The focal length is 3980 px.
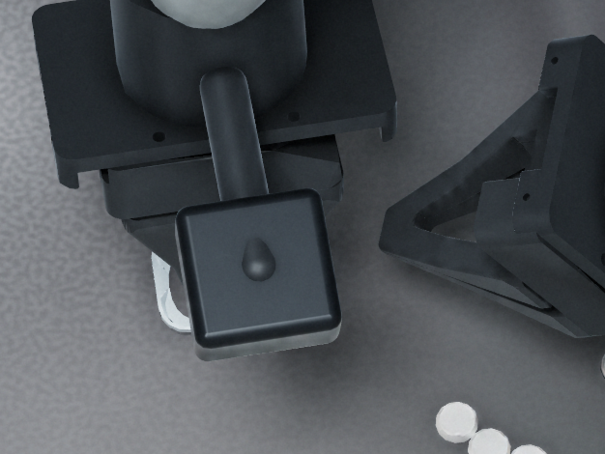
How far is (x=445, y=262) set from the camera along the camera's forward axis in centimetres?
121.8

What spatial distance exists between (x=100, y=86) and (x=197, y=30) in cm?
5.5

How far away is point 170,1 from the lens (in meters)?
1.13

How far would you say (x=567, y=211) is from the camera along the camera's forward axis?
115.3cm

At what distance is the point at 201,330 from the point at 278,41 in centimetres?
9.5

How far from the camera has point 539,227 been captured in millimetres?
1148

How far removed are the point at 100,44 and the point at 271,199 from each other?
0.10 m

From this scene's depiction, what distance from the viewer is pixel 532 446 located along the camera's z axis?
127.1cm

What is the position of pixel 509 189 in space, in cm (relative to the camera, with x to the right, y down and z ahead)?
(6.0, -1.1, 116.0)

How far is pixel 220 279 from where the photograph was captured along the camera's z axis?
111.6cm

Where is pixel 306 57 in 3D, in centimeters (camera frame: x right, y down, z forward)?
(0.1, -5.1, 118.5)

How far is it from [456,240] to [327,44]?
0.08m

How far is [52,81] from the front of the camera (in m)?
1.18

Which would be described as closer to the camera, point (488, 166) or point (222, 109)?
point (222, 109)

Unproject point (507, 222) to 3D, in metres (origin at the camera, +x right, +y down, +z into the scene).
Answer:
(0.060, -0.001, 1.155)

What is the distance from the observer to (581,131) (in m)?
1.16

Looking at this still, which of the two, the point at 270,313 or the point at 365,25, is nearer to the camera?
the point at 270,313

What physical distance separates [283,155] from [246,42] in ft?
0.16

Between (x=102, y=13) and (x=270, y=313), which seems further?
(x=102, y=13)

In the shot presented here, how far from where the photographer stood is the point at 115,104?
117.5cm

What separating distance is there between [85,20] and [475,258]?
0.452ft
